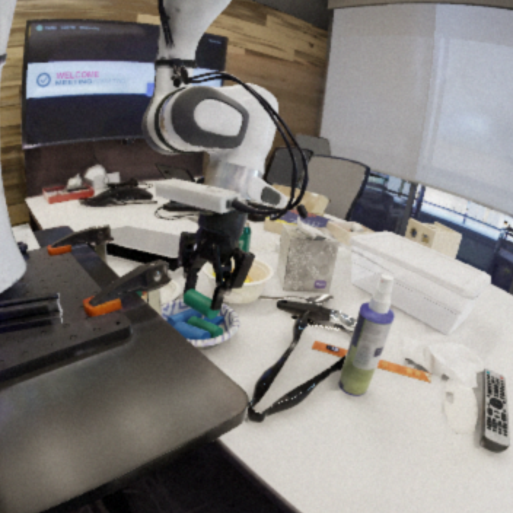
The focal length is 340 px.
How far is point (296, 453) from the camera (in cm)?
39.6
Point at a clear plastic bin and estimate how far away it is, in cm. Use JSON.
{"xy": [446, 308], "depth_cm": 64.5}
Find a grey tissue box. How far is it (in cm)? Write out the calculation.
Position in the image: (298, 273)
Edge pixels: (312, 292), (319, 227)
Size in pixels = √((319 - 312)² + (292 - 227)²) = 65 px
Actual size ≈ 15.3 cm
Distance from the camera = focal length · actual size / size in pixels = 340 · 15.3 / 65 = 80.0 cm
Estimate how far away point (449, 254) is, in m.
0.996
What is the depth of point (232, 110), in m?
0.401
